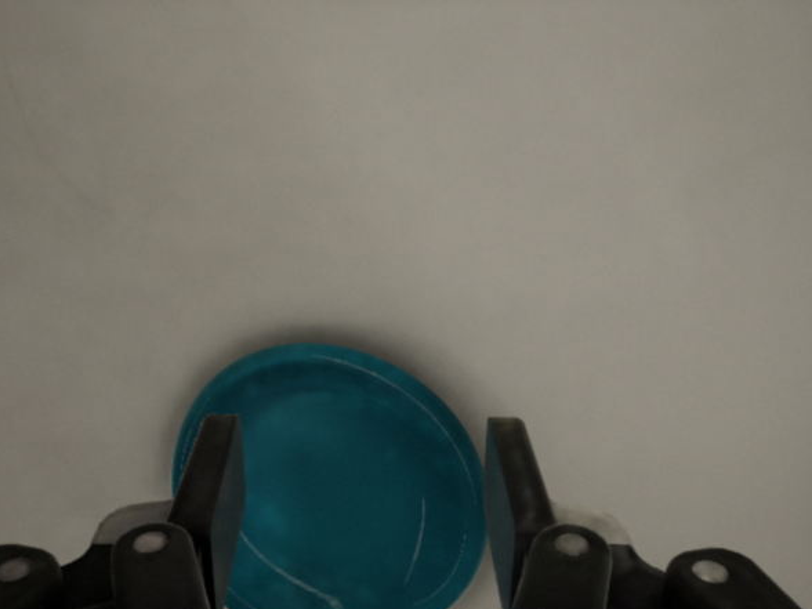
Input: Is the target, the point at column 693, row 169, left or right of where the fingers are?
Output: right
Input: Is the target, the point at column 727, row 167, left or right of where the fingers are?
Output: right
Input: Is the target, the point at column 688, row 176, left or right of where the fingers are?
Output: right
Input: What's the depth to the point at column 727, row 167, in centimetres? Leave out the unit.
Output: 23
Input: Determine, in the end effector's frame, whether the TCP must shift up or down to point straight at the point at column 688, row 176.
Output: up
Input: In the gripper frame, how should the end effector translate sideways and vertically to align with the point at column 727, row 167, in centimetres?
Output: right 9; up 4
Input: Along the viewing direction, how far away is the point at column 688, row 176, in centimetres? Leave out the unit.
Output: 23
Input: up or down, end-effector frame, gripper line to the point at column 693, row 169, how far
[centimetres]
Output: up 4
